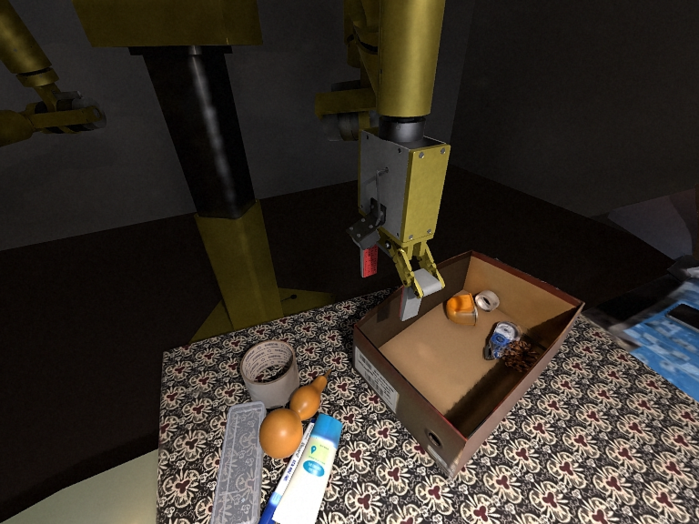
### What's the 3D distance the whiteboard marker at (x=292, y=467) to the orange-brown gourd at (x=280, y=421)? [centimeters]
5.7 centimeters

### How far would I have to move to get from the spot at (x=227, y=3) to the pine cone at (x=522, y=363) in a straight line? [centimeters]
80.3 centimeters

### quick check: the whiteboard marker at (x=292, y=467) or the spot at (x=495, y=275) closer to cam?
the whiteboard marker at (x=292, y=467)

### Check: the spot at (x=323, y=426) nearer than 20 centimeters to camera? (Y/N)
N

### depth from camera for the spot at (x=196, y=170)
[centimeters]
72.7 centimeters

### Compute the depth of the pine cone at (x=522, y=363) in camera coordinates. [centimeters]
46.5 centimeters

